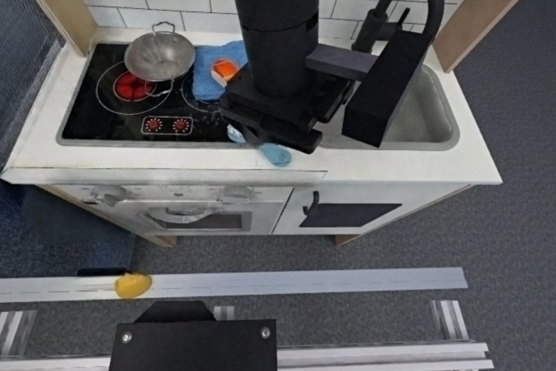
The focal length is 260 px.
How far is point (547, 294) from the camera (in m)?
0.950
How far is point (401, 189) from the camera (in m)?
0.405
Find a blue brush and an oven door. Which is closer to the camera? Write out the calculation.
Blue brush: at (271, 151), depth ≈ 34.8 cm
Oven door: at (252, 212), depth ≈ 50.2 cm
Compare the depths: 34.8 < 50.2
Closer to the camera: blue brush
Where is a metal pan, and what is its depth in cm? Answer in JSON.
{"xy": [161, 56], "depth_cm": 40.7}
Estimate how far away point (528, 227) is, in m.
1.060
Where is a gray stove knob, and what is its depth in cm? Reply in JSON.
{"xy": [106, 194], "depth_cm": 35.6}
